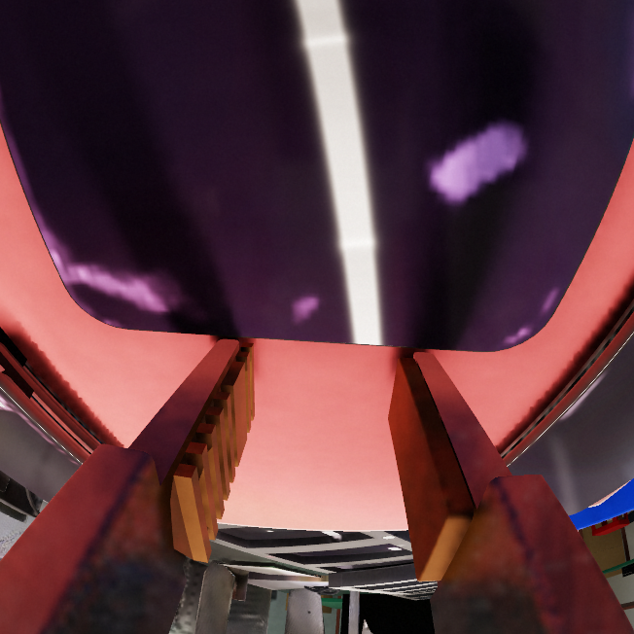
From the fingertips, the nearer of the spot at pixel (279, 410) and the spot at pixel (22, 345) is the spot at pixel (279, 410).
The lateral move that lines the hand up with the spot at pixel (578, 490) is ten centimetres to the right.
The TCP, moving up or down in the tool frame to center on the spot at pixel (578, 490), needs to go six centimetres down.
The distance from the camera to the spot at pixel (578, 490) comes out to eleven centimetres.
